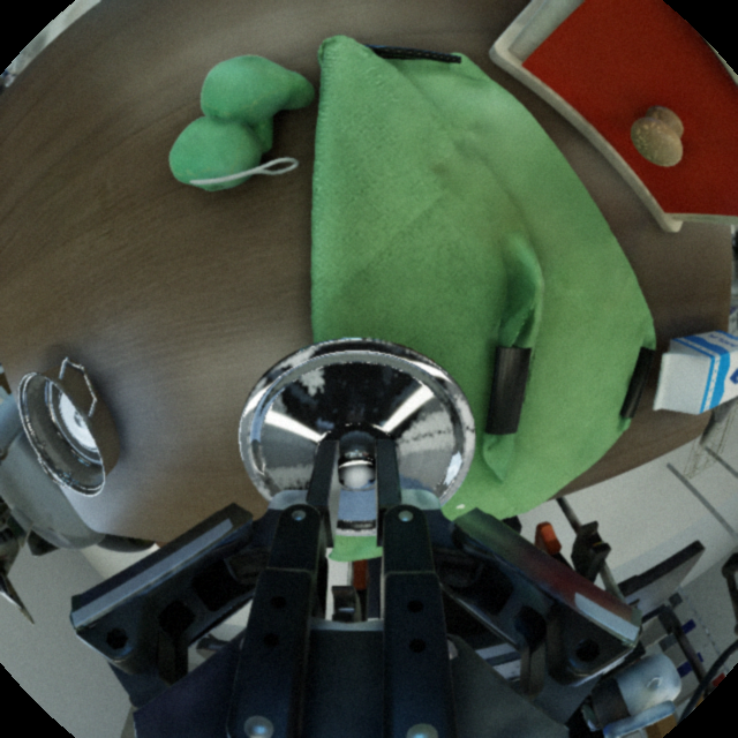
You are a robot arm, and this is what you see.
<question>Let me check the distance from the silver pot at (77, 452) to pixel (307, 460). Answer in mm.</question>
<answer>225 mm.</answer>
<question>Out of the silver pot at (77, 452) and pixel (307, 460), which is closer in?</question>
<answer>Pixel (307, 460).</answer>
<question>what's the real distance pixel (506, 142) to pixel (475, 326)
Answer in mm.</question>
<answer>92 mm.</answer>
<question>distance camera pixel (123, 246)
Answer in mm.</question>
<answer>135 mm.</answer>
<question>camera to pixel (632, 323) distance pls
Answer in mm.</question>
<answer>147 mm.</answer>
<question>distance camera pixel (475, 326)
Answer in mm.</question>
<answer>148 mm.</answer>
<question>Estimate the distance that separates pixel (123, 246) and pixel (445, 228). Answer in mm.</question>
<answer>169 mm.</answer>
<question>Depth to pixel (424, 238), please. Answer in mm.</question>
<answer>134 mm.</answer>
